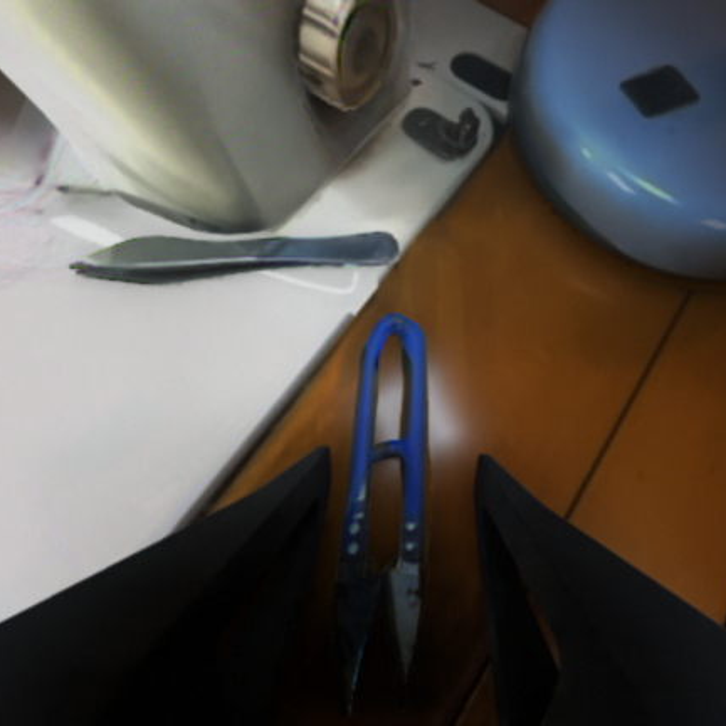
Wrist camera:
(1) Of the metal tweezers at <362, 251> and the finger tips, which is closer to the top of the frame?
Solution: The metal tweezers at <362, 251>.
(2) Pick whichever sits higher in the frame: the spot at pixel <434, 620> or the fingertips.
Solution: The fingertips.
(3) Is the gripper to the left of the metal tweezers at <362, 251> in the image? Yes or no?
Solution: No.
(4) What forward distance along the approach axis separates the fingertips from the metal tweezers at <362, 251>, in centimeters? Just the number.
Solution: 4.5
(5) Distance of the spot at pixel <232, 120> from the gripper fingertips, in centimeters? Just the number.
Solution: 10.5
